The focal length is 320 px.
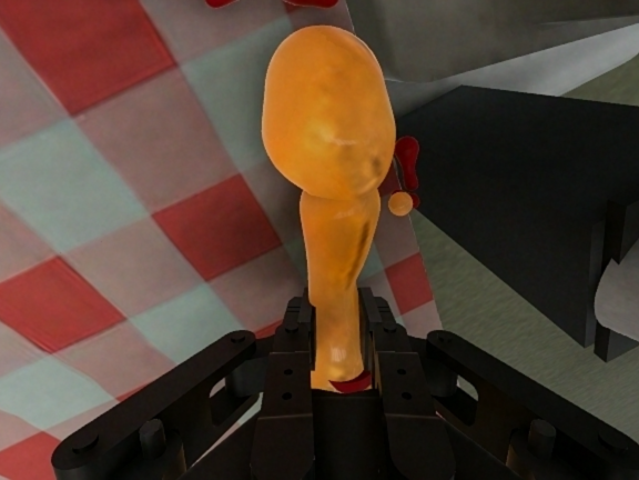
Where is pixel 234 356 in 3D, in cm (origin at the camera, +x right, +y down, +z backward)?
(-2.7, 3.7, -10.4)

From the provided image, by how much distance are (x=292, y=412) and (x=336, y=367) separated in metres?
0.072

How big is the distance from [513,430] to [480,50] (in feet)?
1.036

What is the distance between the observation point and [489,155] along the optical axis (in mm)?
313

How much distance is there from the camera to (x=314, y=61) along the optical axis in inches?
3.43

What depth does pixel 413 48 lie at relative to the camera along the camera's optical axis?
1.020 feet

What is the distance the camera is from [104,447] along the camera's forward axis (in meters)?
0.073

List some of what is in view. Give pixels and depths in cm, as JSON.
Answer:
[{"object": "orange rubber chicken", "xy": [315, 83], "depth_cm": 8.7}]

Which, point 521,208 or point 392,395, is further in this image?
point 521,208

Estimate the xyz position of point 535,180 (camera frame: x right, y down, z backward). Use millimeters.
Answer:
(176, -49, -257)

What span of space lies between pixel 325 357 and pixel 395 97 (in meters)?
0.449

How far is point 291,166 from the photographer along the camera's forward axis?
0.106m

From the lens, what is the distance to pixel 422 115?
0.465 meters

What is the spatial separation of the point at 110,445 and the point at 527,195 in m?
0.285

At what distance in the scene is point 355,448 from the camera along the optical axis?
0.072 meters

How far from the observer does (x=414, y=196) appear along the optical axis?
0.416 ft

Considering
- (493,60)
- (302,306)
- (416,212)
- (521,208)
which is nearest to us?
(302,306)

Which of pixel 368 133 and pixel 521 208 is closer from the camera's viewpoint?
pixel 368 133
